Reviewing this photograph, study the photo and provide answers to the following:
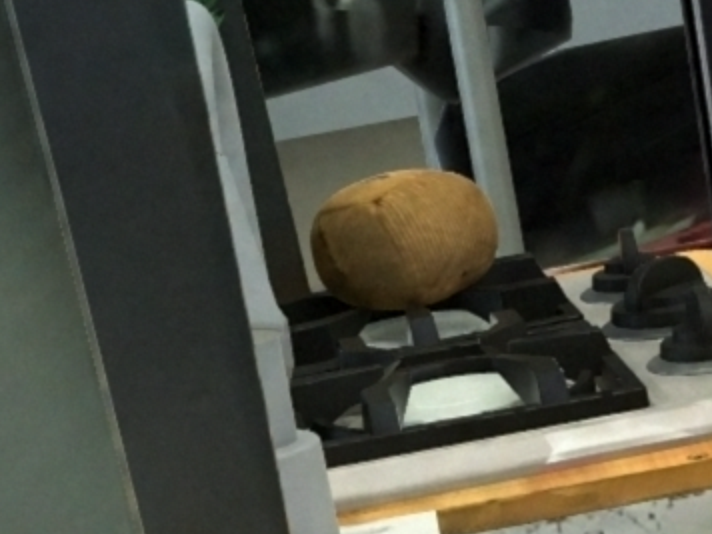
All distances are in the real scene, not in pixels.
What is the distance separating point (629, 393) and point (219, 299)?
41.4 centimetres

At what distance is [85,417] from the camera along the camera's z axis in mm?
448

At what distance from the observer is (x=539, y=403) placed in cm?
118.1

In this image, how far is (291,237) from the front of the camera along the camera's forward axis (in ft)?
4.84

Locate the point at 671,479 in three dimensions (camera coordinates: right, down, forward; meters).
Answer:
(0.118, 0.080, 1.151)

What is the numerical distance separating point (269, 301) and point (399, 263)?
1.542ft

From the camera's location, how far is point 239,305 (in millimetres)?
791

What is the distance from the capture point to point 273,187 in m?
1.47

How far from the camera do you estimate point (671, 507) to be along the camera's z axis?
1.15 m

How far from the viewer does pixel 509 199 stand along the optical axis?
6.703 feet

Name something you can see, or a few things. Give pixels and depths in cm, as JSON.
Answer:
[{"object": "brown potato", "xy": [417, 247], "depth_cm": 133.3}, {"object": "hob knob", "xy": [699, 331], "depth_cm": 122.9}]

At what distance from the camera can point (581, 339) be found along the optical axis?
1.24 metres

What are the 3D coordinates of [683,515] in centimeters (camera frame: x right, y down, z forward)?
(12.3, 9.4, 115.3)
